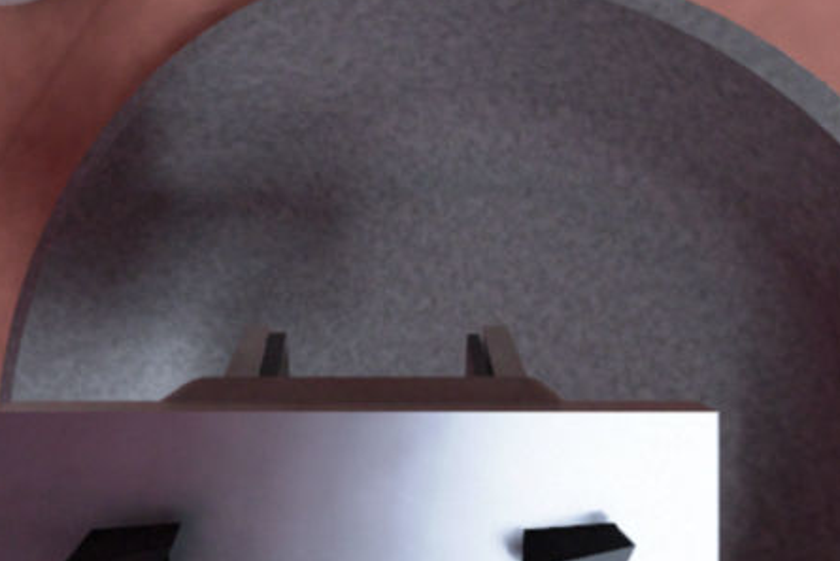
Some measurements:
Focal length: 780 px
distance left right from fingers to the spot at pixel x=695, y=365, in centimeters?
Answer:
Right 9.7 centimeters.
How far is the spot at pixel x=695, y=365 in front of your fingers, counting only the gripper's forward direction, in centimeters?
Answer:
Around 9.0 centimeters.
